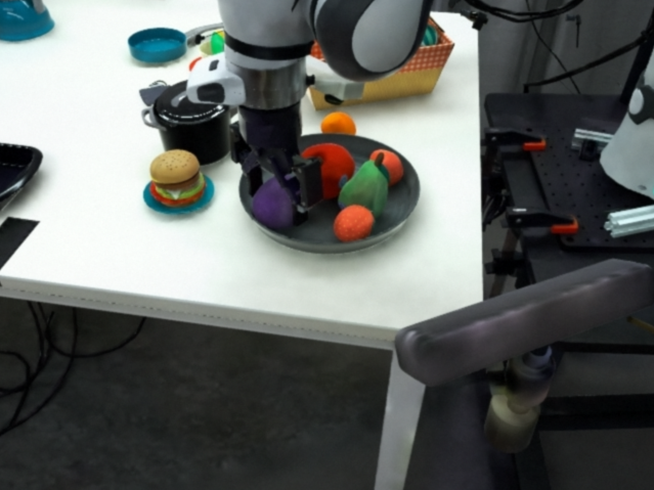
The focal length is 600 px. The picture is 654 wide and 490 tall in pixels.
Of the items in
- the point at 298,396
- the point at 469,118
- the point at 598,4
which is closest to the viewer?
the point at 469,118

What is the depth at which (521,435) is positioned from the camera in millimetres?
427

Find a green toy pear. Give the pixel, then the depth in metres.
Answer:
[364, 192], 0.773 metres

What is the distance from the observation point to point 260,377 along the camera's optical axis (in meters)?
1.53

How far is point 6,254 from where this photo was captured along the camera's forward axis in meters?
0.78

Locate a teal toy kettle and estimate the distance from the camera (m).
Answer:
(23, 26), 1.228 m

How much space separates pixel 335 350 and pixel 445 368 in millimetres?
1278

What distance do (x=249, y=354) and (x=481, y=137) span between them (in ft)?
3.72

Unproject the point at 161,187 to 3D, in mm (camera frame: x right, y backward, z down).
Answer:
(-228, -819, -79)

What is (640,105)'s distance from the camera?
81.9cm

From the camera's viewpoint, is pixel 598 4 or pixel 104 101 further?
pixel 598 4

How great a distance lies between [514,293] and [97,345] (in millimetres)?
1455

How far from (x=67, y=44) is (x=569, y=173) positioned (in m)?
1.01

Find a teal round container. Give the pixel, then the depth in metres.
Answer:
(154, 41), 1.229 metres

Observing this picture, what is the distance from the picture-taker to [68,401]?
1480 mm

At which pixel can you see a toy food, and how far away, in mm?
[174,166], 807 mm

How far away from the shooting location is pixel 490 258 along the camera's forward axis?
6.103 ft

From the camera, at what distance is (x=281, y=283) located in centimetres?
73.8

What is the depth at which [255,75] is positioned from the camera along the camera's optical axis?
2.029 ft

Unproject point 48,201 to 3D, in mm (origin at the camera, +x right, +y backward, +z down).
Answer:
(-402, -859, -63)

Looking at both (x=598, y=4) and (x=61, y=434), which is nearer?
(x=61, y=434)
